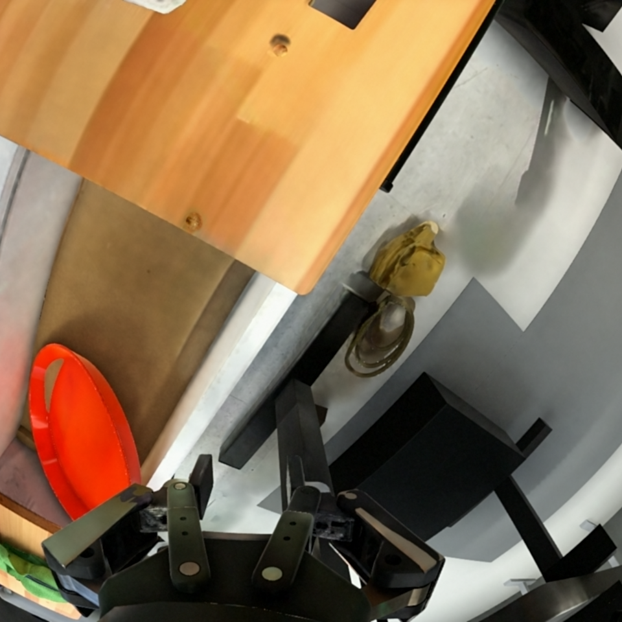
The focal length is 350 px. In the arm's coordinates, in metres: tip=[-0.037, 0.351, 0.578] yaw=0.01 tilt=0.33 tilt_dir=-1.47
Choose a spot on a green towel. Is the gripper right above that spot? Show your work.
Green towel: pixel (45, 586)
Going straight down, the gripper lands at: (256, 248)
Gap right in the picture ≈ -0.249 m
Gap up in the picture ≈ -0.240 m
Picture right, in the arm's axes = (cos(yaw), sin(yaw)) = (cos(0.01), sin(0.01)) = (1.000, 0.010)
Picture up, in the arm's axes = (-sin(yaw), cos(yaw)) = (-0.010, 1.000)
Move = gap right × picture right + gap up × picture up = -0.249 × (1.000, 0.010) + (-0.240) × (-0.010, 1.000) = (-0.247, -0.242) m
New position = tip + move = (-0.037, 0.351) + (-0.247, -0.242) = (-0.284, 0.109) m
Distance to move = √((-0.247)² + (-0.242)²) = 0.346 m
Lined up (within 0.02 m)? 0.346 ≥ 0.02, so no
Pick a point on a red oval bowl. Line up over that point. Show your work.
Red oval bowl: pixel (78, 459)
Going straight down, the gripper lands at: (256, 248)
Gap right in the picture ≈ -0.168 m
Gap up in the picture ≈ -0.082 m
Picture right, in the arm's axes = (cos(yaw), sin(yaw)) = (cos(0.01), sin(0.01)) = (1.000, 0.010)
Picture up, in the arm's axes = (-sin(yaw), cos(yaw)) = (-0.010, 1.000)
Move = gap right × picture right + gap up × picture up = -0.168 × (1.000, 0.010) + (-0.082) × (-0.010, 1.000) = (-0.167, -0.084) m
New position = tip + move = (-0.037, 0.351) + (-0.167, -0.084) = (-0.204, 0.267) m
Distance to move = √((-0.167)² + (-0.084)²) = 0.187 m
Lined up already (within 0.02 m)? 0.187 ≥ 0.02, so no
